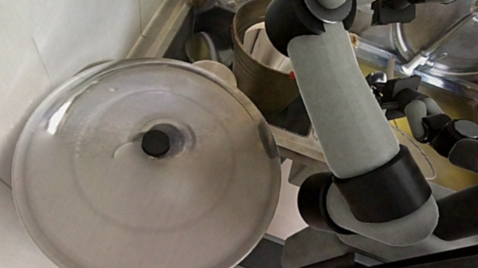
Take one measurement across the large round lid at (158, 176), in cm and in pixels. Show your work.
True size ≈ 45.3 cm
Edge pixels: (11, 176), (281, 176)
Size in pixels = 281 - 11 = 270 px
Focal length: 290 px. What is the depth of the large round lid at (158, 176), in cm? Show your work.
Distance = focal length * true size / size in pixels = 290 * 45.3 / 270 = 48.7 cm
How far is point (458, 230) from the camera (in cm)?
38.7
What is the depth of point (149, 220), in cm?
45.3
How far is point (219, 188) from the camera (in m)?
0.492
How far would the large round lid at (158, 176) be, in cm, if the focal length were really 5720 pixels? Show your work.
Distance = focal length * true size / size in pixels = 5720 * 45.3 / 270 = 959.7 cm
